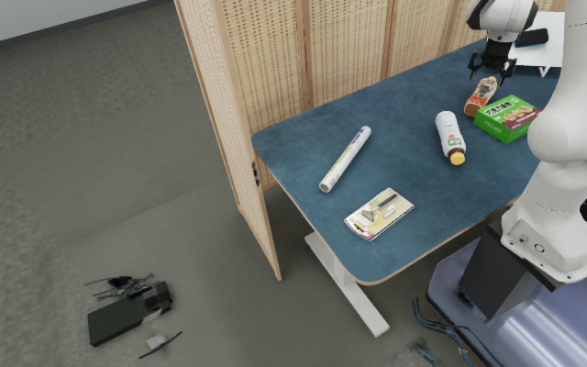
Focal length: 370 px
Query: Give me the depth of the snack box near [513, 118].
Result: I'd say 119.7 cm.
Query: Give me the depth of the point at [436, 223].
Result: I'd say 101.0 cm.
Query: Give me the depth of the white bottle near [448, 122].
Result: I'd say 120.2 cm.
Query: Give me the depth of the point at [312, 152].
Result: I'd say 125.0 cm.
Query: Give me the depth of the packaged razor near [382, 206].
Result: I'd say 103.9 cm.
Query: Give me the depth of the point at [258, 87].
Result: I'd say 163.6 cm.
